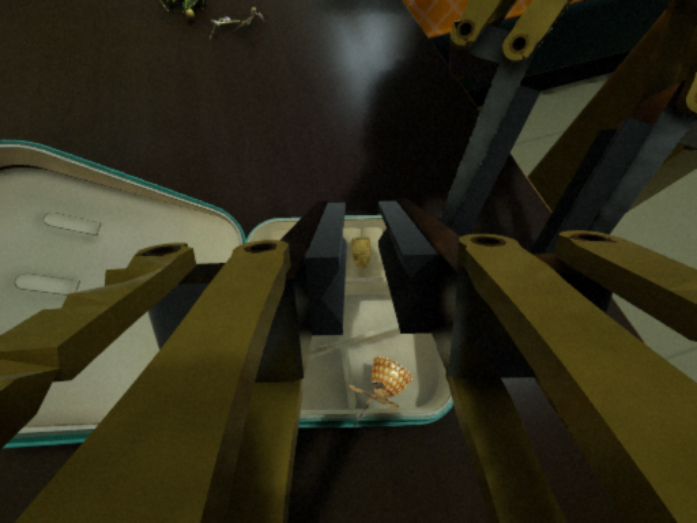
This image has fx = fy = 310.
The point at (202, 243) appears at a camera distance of 140 mm.
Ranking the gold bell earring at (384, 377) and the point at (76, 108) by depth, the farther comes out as the point at (76, 108).
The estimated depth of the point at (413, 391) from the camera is 146 mm.
